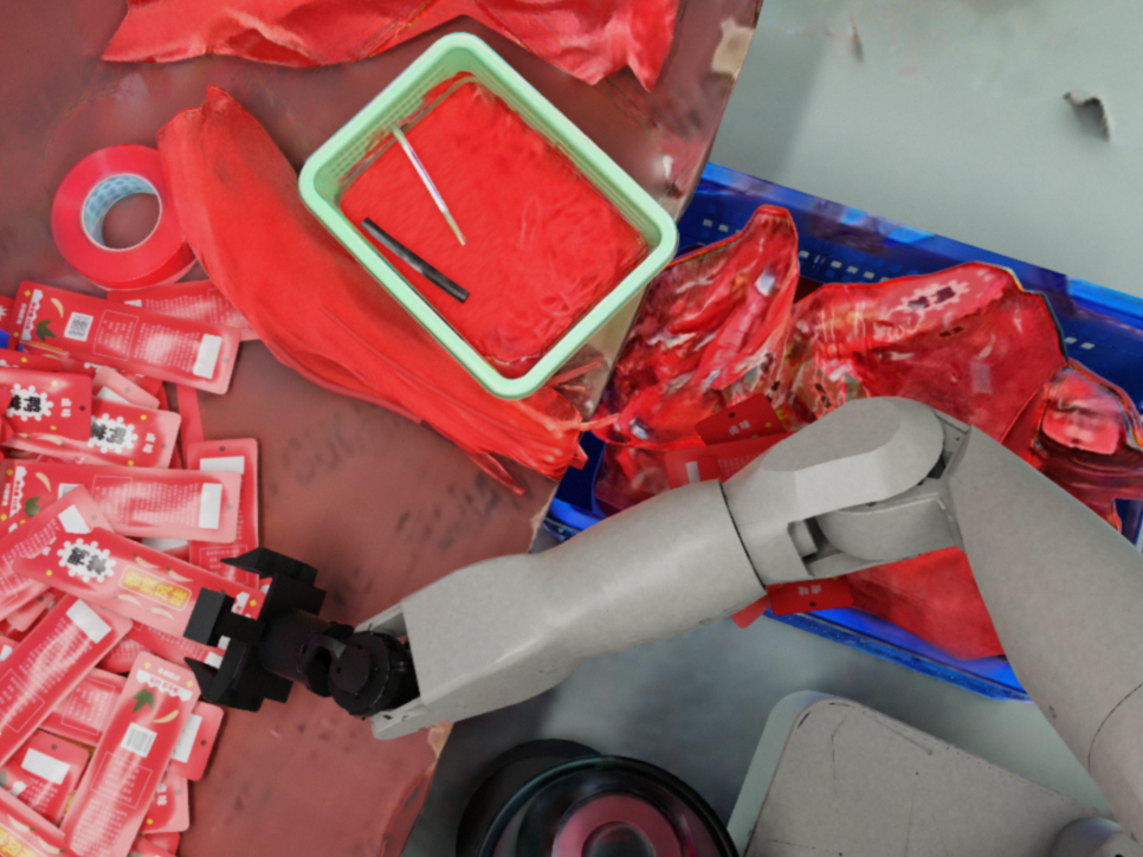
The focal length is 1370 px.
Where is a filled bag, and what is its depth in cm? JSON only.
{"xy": [924, 350], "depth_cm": 135.1}
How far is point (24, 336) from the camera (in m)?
1.385
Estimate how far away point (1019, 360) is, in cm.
133.9
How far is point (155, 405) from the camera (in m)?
1.359
